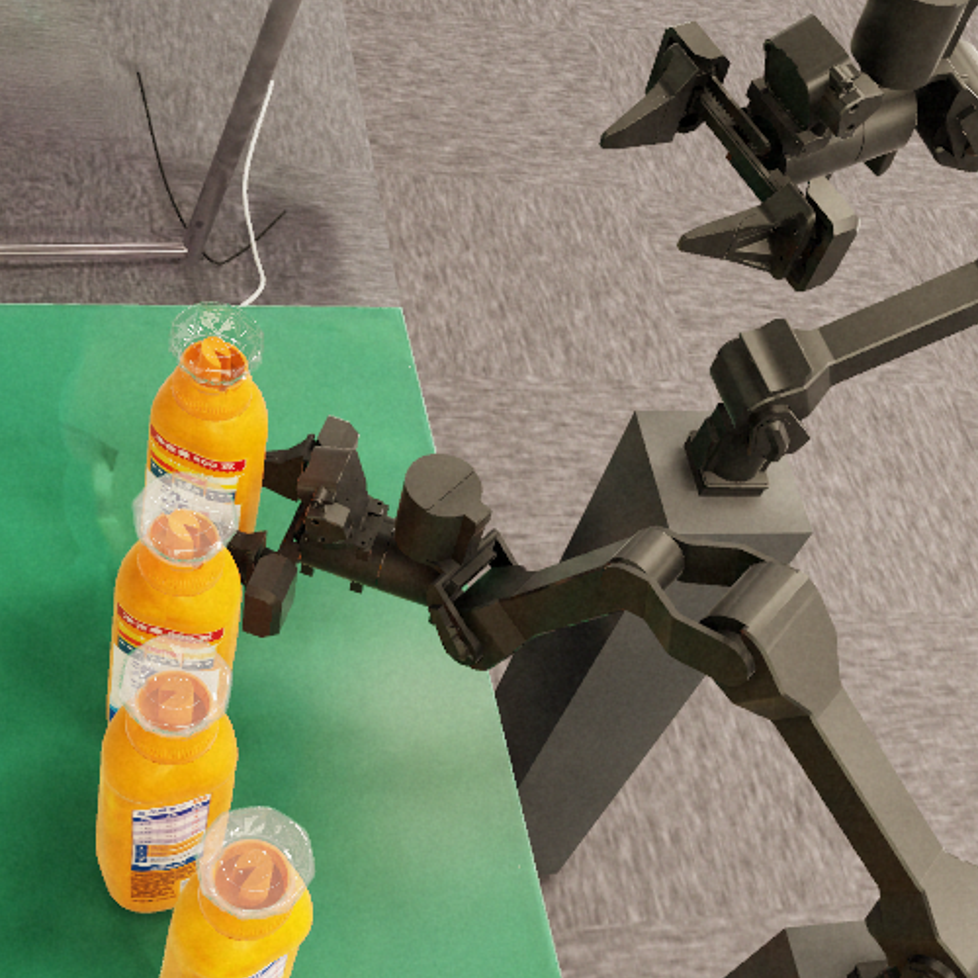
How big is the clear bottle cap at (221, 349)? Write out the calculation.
Physical span ~ 6.4 cm
Edges: (183, 311), (248, 376)
Span in pixels = sqrt((248 - 183)**2 + (376 - 311)**2) = 92 px
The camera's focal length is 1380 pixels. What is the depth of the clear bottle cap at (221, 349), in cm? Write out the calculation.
Distance from the camera = focal length * physical span / span in pixels = 1380 * 6.4 / 92 = 96.0 cm
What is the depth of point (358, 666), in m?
1.185
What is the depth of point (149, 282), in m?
2.342
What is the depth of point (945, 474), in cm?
254.0
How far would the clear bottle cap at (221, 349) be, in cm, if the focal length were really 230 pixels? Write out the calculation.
Distance from the camera = focal length * physical span / span in pixels = 230 * 6.4 / 92 = 16.0 cm
